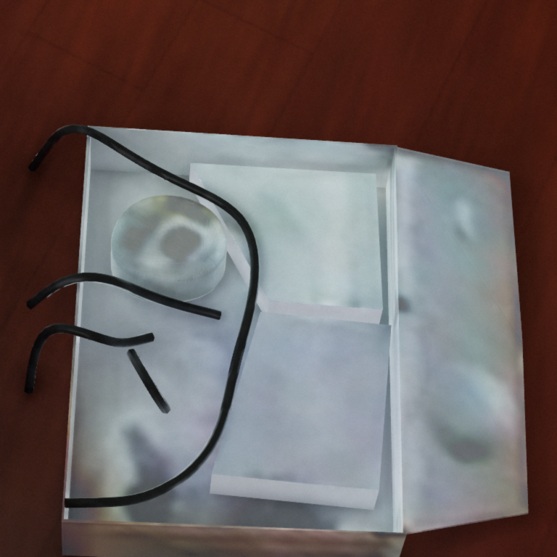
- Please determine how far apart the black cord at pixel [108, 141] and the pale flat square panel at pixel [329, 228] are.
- The vector from the black cord at pixel [108, 141] to the pale flat square panel at pixel [329, 228] has a length of 0.20 m.
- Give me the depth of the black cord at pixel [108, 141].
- The range from the camera to the black cord at pixel [108, 141] is 1.83 m.
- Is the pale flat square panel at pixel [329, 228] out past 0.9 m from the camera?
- yes
